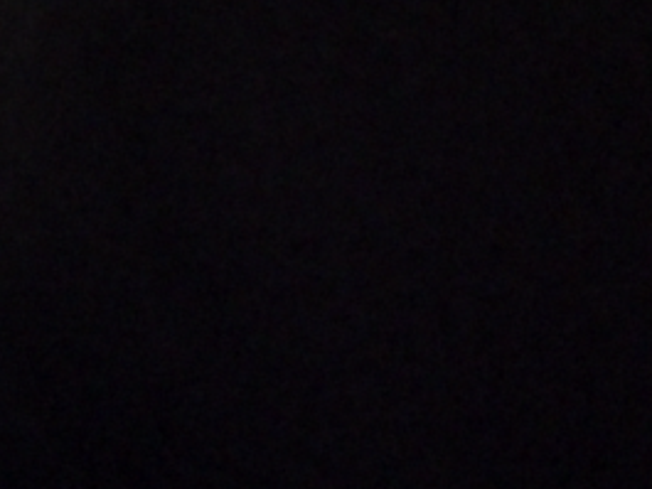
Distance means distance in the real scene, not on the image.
the point at (296,11) / the point at (111,23) distance - 0.6 cm
est. distance the point at (151,43) to the point at (586,394) - 1.8 cm
estimated depth of the point at (586,394) - 5.2 cm
straight-line distance the point at (43,187) to the point at (439,379) - 1.4 cm
depth of the point at (151,43) - 5.0 cm
depth to the point at (439,379) - 5.3 cm
